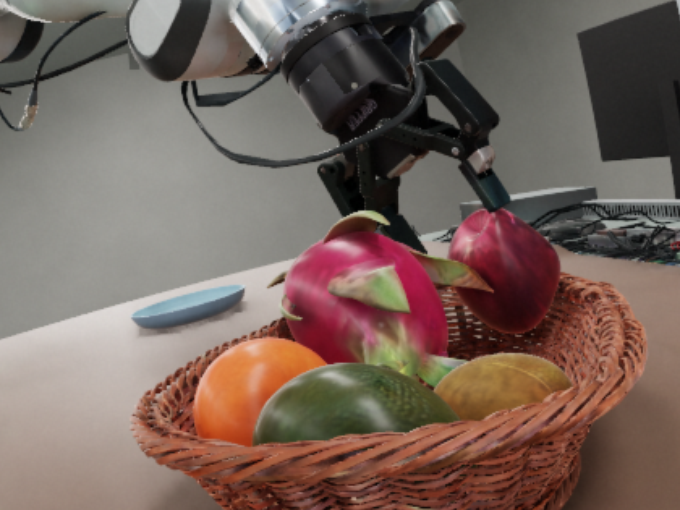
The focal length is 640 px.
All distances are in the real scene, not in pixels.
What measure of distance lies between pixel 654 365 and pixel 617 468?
157 mm

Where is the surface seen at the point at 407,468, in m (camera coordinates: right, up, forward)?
(0.020, -0.062, 0.181)

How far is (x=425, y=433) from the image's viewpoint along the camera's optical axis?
186mm

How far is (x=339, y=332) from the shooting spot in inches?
14.31

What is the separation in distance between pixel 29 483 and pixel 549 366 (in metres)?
0.372

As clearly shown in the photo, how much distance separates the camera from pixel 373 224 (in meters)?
0.407

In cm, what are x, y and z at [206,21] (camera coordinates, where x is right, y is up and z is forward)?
(-9.8, 18.2, 46.8)

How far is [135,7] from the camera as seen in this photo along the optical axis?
0.485m

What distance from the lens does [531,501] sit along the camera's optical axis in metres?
0.232

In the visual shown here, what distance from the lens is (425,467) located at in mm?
183

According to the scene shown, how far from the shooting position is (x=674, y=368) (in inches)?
15.64

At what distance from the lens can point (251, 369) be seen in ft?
0.923

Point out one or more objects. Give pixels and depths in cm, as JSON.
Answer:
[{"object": "light blue plate", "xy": [191, 308], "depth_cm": 95.2}]

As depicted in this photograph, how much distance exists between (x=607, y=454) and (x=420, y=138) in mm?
227
